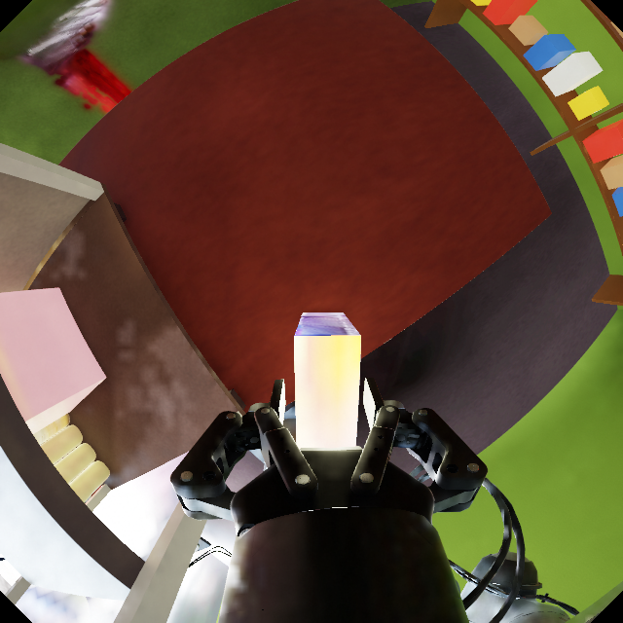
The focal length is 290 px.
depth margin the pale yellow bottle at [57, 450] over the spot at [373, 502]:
13 cm
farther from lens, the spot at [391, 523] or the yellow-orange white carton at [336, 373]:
the yellow-orange white carton at [336, 373]
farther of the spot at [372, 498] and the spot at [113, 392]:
the spot at [113, 392]
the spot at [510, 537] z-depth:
10 cm
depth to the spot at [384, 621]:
3 cm
